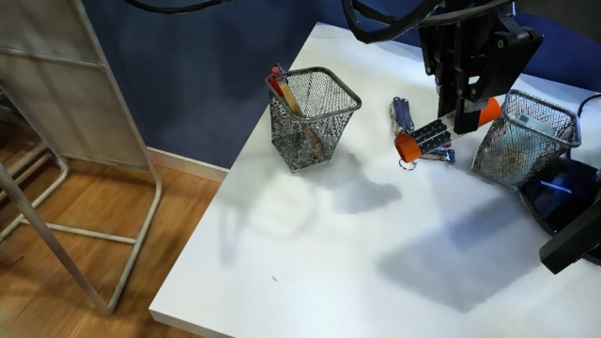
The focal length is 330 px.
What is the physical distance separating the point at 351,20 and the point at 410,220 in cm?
30.8

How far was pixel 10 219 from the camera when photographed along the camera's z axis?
1.12m

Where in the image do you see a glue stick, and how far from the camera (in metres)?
(438,133), 0.321 metres

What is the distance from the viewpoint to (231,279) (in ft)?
1.11

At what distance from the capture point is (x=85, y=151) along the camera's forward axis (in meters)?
1.17

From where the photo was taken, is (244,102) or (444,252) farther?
(244,102)

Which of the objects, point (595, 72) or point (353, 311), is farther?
point (595, 72)

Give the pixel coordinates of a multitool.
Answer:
(396, 115)

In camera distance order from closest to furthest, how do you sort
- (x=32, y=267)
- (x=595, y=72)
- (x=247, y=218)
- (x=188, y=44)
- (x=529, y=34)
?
(x=529, y=34) → (x=247, y=218) → (x=595, y=72) → (x=188, y=44) → (x=32, y=267)

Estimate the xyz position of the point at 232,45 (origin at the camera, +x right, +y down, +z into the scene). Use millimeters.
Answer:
(-194, -353, 933)

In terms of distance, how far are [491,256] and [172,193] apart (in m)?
1.16

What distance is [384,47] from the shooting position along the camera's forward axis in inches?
30.55

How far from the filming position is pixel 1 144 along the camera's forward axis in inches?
52.45

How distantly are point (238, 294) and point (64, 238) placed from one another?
107.3 centimetres

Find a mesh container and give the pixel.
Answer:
(295, 169)

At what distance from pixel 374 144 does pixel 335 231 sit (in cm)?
18.7

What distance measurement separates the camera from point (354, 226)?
16.04 inches

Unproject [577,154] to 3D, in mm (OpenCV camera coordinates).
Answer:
(495, -26, 585)

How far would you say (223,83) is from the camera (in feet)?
3.38

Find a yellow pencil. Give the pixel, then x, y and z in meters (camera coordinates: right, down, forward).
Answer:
(279, 80), at (-0.021, -0.088, 0.325)

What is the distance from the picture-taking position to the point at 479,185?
492mm
